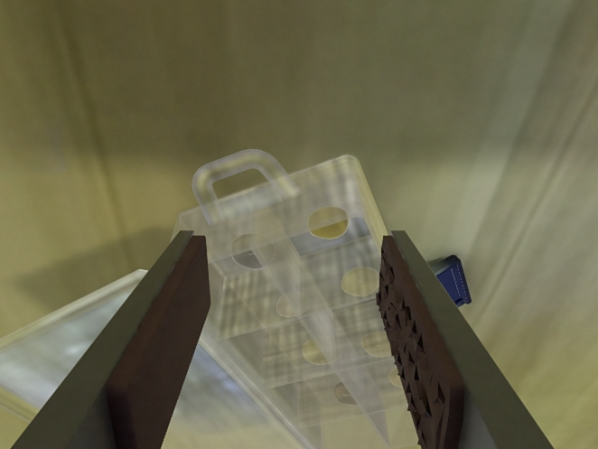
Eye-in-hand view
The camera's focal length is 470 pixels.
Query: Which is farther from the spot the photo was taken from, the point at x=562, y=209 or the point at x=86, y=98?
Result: The point at x=562, y=209
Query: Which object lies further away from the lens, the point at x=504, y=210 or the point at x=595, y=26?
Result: The point at x=504, y=210
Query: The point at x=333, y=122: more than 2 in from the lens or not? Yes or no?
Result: Yes
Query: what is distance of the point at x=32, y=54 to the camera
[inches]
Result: Approx. 4.7 in
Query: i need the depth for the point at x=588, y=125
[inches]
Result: Approx. 5.3 in
